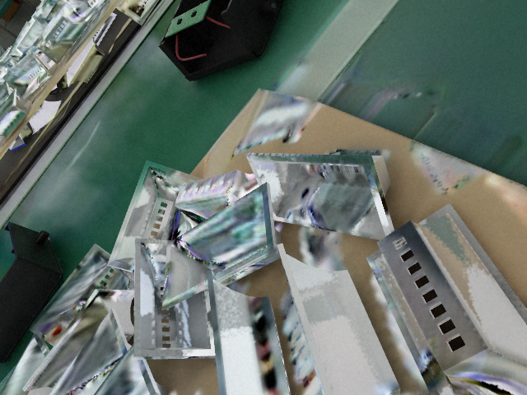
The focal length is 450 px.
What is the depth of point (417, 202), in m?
0.161
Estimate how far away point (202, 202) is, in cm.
22.0
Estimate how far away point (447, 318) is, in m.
0.115
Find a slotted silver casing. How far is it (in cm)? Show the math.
Location: (476, 275)
Edges: (403, 337), (511, 287)
Span in pixels = √((511 − 403)² + (337 − 287)²) = 119 px
Real span ≈ 3.4 cm
Depth = focal length × real span ÷ span in pixels = 450 × 3.4 ÷ 119 = 12.9 cm
